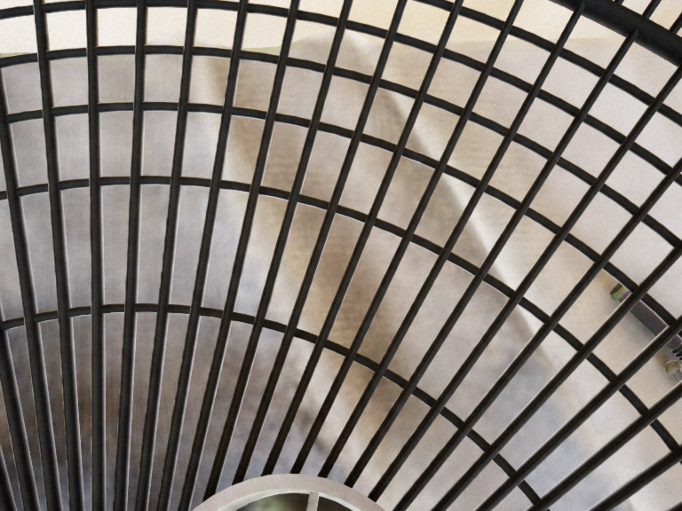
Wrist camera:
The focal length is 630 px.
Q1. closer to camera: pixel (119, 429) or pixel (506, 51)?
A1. pixel (119, 429)

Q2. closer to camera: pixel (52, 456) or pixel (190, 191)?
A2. pixel (52, 456)

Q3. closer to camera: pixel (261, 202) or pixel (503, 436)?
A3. pixel (503, 436)

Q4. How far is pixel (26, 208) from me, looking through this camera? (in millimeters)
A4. 166

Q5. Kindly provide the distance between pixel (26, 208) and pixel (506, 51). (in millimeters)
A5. 160

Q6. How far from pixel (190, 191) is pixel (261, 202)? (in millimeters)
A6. 20

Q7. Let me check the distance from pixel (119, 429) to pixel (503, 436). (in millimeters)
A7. 80

